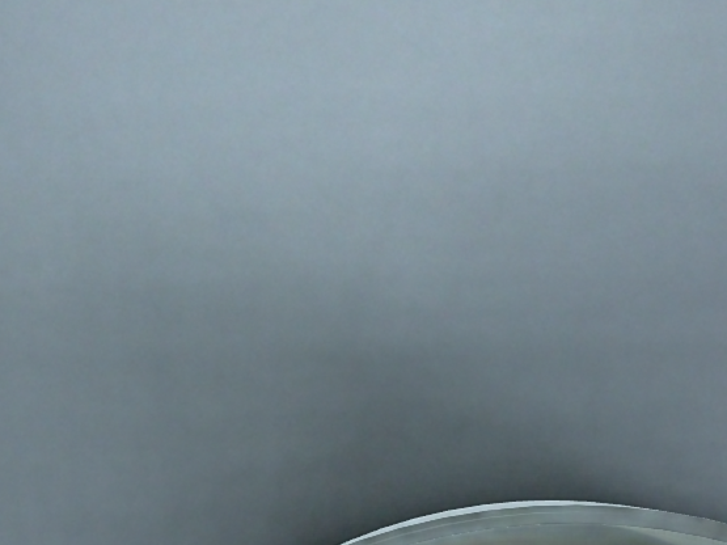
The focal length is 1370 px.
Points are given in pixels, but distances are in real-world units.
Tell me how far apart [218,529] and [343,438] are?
0.79 inches

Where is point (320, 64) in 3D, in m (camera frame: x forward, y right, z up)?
(0.167, -0.005, 0.025)

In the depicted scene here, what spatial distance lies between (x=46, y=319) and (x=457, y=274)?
0.169 ft

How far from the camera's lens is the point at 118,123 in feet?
0.55

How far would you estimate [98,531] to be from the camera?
0.17m

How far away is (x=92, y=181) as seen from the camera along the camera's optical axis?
0.556 ft

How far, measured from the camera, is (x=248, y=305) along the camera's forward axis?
0.17 meters

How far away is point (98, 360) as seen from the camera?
172mm

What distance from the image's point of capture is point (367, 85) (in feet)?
0.55

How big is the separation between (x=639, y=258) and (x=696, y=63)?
0.03 metres

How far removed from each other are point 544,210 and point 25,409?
70 millimetres

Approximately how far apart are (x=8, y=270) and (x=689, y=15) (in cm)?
8.9

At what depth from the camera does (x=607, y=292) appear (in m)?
0.17

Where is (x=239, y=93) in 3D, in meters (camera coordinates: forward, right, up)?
(0.168, -0.015, 0.022)

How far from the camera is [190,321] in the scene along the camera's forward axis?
17.1 centimetres

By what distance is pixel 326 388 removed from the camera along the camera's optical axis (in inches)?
6.77

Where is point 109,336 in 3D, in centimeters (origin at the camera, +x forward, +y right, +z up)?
(17.2, -3.2, -0.8)
